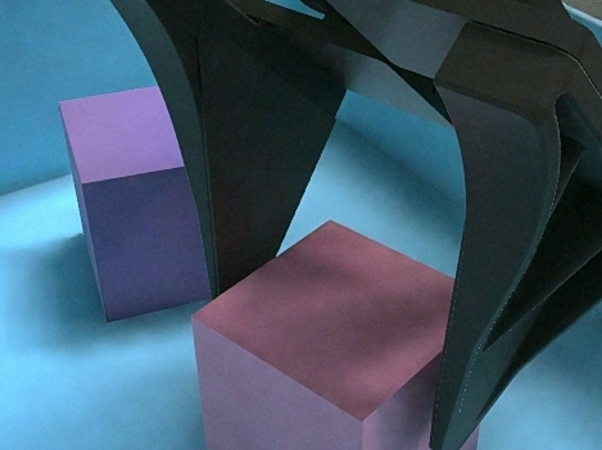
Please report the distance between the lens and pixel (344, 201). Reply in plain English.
412 millimeters from the camera.
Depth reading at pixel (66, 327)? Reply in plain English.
It's roughly 351 millimeters from the lens.
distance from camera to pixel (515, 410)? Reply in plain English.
Close to 313 millimeters.
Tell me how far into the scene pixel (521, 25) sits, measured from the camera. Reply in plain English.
Roughly 163 millimeters.
